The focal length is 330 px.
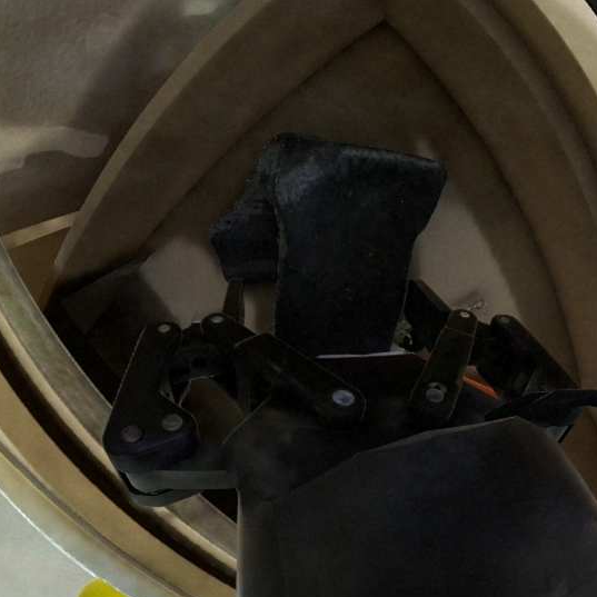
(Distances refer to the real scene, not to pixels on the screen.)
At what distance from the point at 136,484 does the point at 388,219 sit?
0.452ft

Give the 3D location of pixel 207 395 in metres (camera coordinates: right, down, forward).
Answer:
(-0.087, 0.094, 0.297)

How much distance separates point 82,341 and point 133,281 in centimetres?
10.8

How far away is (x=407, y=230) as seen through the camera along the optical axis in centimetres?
14.4

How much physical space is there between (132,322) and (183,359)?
214 millimetres

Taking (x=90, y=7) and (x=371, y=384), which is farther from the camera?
(x=90, y=7)

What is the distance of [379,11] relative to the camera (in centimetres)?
11.9

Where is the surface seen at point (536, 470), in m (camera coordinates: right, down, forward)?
(0.034, 0.024, 0.033)

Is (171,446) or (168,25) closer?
(171,446)

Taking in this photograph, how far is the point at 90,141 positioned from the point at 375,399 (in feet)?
1.11

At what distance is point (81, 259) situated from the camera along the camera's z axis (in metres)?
0.16

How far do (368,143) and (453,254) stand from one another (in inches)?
3.23

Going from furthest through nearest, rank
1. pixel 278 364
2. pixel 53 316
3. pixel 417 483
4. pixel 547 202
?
pixel 53 316
pixel 547 202
pixel 278 364
pixel 417 483

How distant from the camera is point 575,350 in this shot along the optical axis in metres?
0.17

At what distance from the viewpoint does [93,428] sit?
0.12m

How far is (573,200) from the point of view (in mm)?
83

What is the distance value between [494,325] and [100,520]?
0.653 ft

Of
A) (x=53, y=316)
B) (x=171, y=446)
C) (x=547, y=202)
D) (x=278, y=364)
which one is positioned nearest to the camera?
(x=171, y=446)

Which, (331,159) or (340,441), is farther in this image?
(331,159)

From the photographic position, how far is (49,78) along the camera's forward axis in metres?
0.15

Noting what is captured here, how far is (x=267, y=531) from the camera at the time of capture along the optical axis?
0.04m

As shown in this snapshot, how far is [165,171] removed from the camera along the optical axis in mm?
151

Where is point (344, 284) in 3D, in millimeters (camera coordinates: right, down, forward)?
(22, -7, 159)
